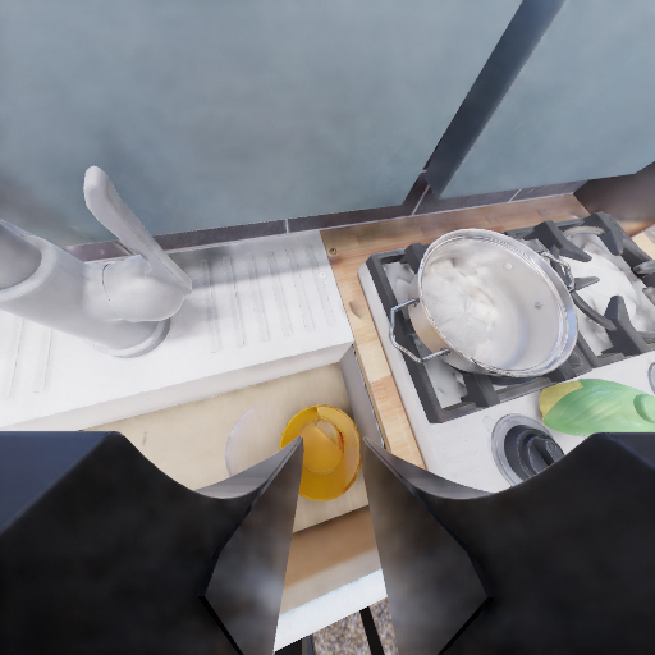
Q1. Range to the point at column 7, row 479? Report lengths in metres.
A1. 0.014

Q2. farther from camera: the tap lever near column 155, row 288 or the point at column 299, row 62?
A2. tap lever near column 155, row 288

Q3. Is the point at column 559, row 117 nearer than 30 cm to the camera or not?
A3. yes

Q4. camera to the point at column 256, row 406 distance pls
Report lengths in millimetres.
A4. 240

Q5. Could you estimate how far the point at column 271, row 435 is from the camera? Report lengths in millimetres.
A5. 231

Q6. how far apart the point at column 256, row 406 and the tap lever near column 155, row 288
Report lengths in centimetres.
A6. 16.4

